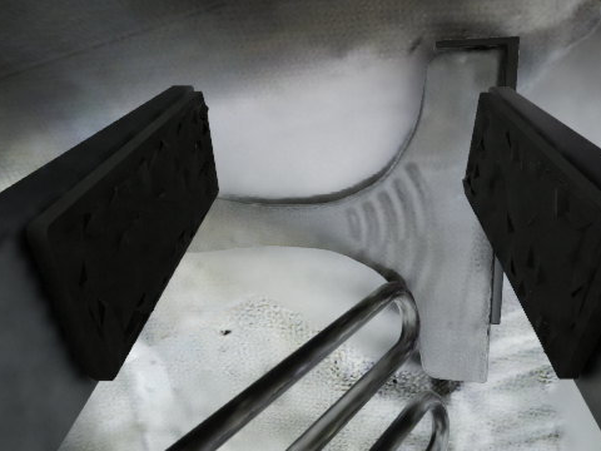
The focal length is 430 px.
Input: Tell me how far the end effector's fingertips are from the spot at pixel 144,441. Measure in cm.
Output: around 21.6 cm
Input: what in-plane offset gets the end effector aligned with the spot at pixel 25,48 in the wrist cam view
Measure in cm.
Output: 10.8 cm left, 0.8 cm up
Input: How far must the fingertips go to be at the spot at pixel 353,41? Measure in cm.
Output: around 9.0 cm
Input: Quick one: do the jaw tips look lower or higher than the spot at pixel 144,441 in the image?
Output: higher
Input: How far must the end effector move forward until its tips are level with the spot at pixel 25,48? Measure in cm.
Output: around 7.0 cm
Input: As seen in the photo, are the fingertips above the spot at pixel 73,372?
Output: yes
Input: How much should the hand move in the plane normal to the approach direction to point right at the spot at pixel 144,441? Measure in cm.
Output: 10.6 cm left, 18.2 cm down
